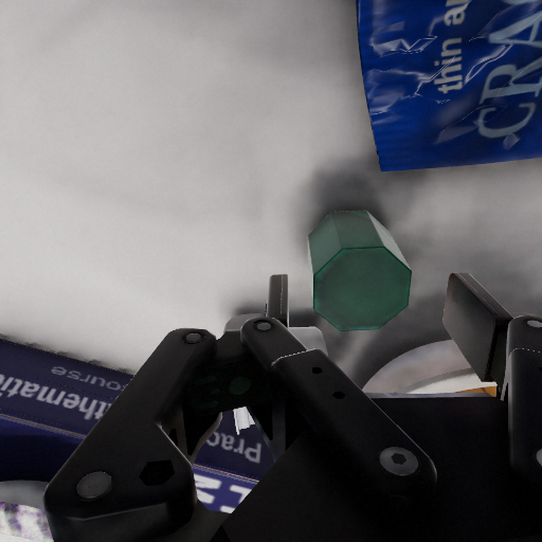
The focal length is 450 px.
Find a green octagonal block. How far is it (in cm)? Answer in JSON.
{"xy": [366, 291], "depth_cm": 17.4}
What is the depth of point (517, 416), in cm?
8.2
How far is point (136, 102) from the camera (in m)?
0.182
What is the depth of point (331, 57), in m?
0.173
